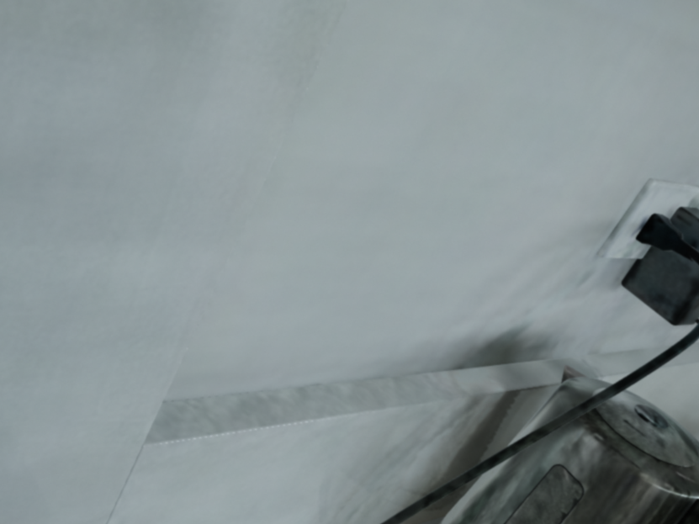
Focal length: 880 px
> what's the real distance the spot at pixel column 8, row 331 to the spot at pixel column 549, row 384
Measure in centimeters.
48.5
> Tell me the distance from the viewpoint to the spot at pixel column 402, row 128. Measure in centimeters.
45.9
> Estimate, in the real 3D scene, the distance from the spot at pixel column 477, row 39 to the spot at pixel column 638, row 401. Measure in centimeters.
34.3
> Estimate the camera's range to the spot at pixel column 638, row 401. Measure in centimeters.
67.0
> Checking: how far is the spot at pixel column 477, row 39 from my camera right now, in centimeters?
45.1
